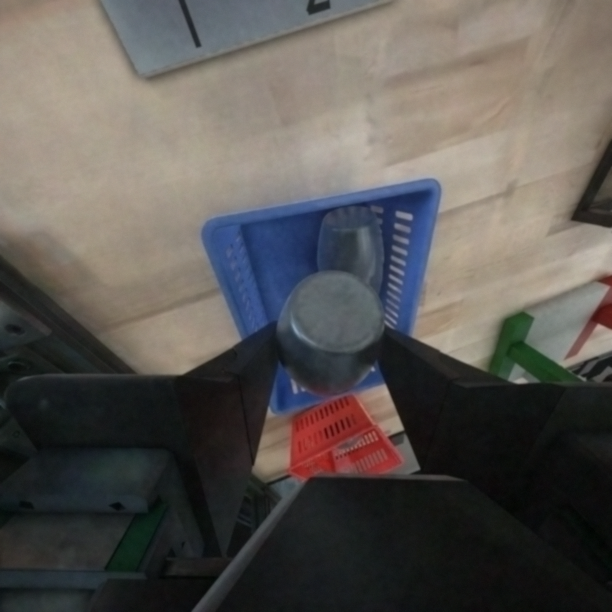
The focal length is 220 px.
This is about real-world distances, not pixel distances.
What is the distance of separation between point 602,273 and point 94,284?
53.3 cm

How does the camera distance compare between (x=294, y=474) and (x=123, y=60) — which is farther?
(x=294, y=474)

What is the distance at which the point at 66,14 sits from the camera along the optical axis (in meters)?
0.090

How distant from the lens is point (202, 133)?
0.389 feet

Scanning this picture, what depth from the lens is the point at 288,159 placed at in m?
0.134

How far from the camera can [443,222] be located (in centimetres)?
18.3

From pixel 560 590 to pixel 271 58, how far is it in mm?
175

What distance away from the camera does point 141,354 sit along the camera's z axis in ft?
0.607

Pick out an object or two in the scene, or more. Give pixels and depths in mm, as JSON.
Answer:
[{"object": "black rack", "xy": [593, 215], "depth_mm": 198}, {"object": "red basket", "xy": [312, 419], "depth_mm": 299}, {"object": "blue basket", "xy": [278, 249], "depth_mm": 160}]

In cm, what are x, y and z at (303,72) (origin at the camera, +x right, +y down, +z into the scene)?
(-0.1, -12.3, 11.5)

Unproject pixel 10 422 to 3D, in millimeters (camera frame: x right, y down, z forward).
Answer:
(-149, 59, 111)

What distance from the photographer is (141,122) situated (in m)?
0.111

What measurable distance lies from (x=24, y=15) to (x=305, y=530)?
0.189 m

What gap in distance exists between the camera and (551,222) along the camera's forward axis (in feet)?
0.691

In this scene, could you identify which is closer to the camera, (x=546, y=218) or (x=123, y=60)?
(x=123, y=60)

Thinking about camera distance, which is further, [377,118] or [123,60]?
[377,118]

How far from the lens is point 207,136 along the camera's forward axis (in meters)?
0.120

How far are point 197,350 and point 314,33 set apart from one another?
22.1cm
